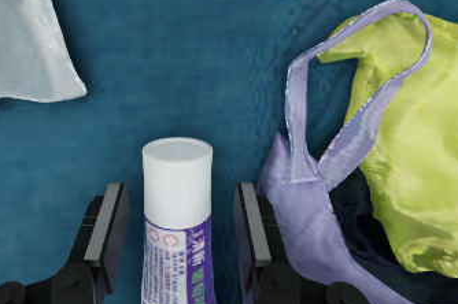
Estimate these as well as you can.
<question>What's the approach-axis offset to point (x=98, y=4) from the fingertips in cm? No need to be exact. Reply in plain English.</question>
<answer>The forward offset of point (x=98, y=4) from the gripper's fingertips along the approach axis is 6 centimeters.</answer>
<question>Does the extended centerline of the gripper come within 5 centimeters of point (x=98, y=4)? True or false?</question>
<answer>false</answer>
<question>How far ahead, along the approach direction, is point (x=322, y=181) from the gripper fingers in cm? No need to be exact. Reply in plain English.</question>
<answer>Counting only the direction the gripper points, point (x=322, y=181) is ahead of the jaw tips by 1 centimeter.</answer>
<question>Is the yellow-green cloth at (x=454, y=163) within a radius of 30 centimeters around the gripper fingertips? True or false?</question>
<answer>true</answer>
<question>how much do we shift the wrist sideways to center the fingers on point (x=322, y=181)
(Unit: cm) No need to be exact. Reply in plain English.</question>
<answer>Relative to the jaws, the side-to-side position of point (x=322, y=181) is 7 centimeters to the right.</answer>
